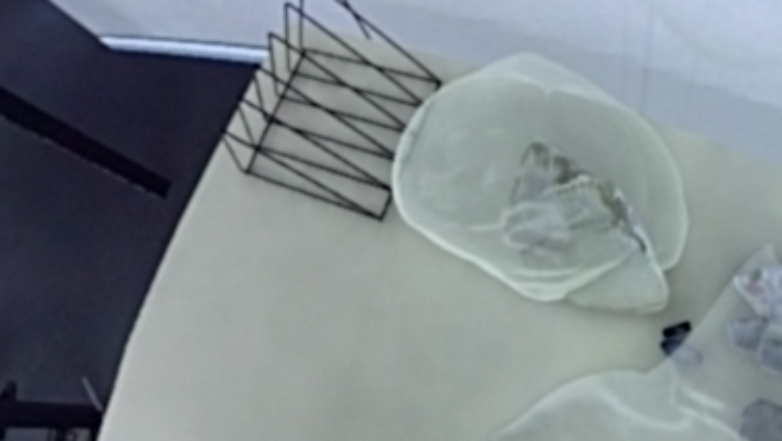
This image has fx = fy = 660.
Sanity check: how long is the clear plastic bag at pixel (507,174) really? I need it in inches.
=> around 10.5 in
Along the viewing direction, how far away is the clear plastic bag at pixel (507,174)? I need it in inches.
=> around 19.0 in
